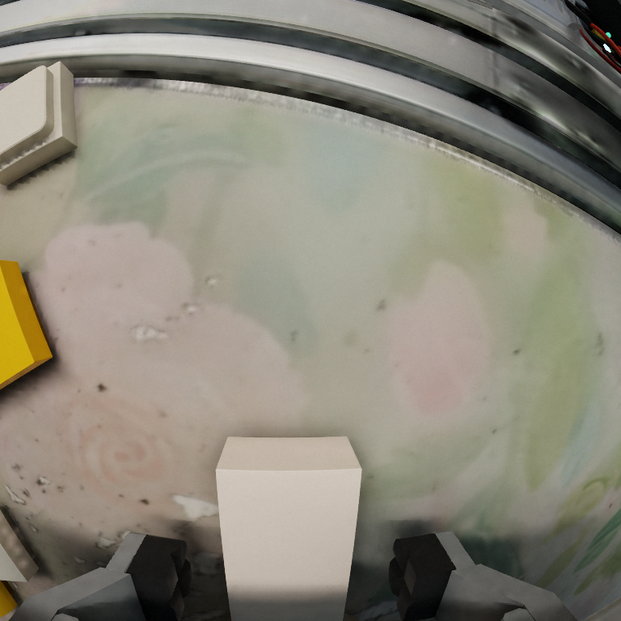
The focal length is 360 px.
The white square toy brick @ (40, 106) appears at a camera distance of 7.4 cm.
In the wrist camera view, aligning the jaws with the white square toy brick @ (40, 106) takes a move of 7.2 cm left and 12.3 cm up.
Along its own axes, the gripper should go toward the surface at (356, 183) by 1.8 cm right and 9.7 cm up.
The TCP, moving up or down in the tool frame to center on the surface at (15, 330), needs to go 5.8 cm up.
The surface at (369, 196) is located 9.8 cm from the end effector's fingertips.
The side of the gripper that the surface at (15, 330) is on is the left.
